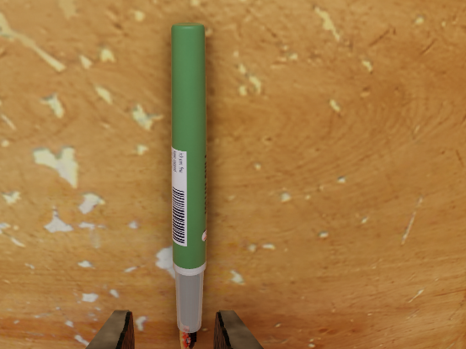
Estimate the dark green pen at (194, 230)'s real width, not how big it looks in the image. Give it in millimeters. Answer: About 10 mm.
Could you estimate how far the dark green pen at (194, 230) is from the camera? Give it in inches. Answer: About 5.4 in.
